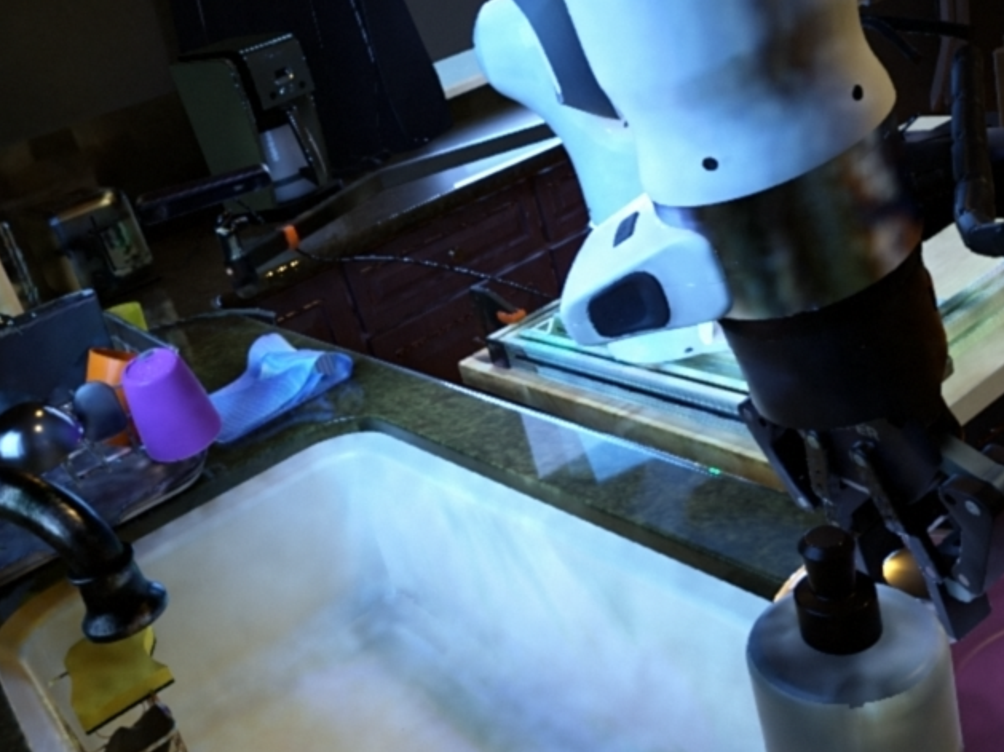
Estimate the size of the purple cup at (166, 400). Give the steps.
Actual span ≈ 9.9 cm
Endpoints: (146, 359), (194, 455)
Apparent span = √((194 − 146)² + (455 − 359)²) = 107 px
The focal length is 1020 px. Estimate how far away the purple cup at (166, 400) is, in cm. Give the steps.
Depth = focal length × actual span ÷ apparent span = 1020 × 9.9 ÷ 107 = 94.4 cm
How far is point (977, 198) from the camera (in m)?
0.320
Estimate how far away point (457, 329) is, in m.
2.074
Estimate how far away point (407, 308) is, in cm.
199.0
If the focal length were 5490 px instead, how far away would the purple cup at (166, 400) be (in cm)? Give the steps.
Depth = focal length × actual span ÷ apparent span = 5490 × 9.9 ÷ 107 = 508.0 cm
